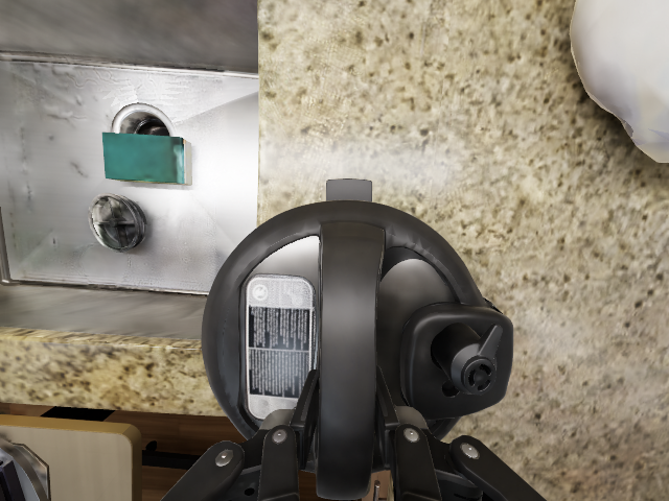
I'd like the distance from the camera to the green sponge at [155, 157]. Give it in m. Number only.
0.329
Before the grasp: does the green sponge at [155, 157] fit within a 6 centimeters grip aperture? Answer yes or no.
No.
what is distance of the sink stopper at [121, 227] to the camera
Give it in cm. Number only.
35.5
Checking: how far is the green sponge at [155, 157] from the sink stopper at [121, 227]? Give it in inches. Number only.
5.5
